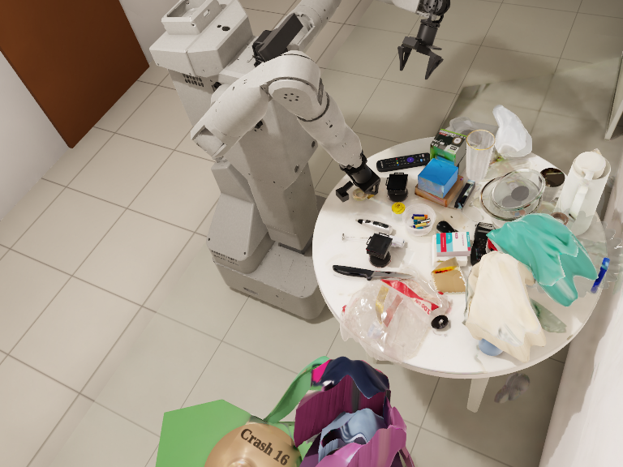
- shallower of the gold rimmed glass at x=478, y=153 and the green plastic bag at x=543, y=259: the green plastic bag
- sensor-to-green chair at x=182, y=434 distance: 5.8 feet
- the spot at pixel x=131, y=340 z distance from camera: 8.1 feet
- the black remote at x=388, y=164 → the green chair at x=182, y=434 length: 3.7 feet
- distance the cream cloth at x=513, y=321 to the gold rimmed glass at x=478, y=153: 1.9 feet
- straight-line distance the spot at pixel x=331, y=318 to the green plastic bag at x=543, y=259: 3.8 feet
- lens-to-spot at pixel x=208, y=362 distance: 7.8 feet
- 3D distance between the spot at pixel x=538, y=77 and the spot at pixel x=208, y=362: 7.7 feet
